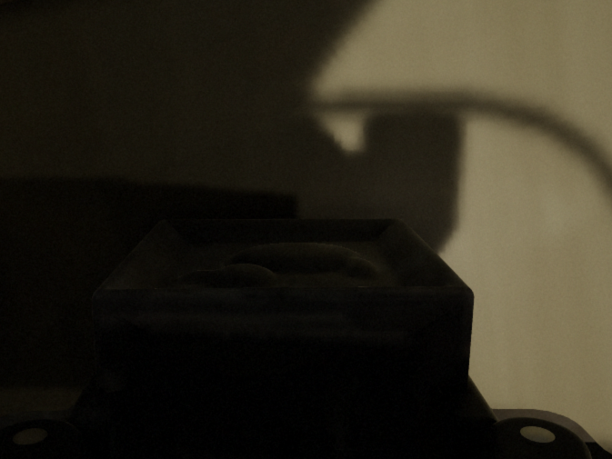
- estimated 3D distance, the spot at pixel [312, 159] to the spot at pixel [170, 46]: 4.5 centimetres
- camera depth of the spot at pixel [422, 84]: 16.0 centimetres
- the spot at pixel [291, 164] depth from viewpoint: 16.3 centimetres
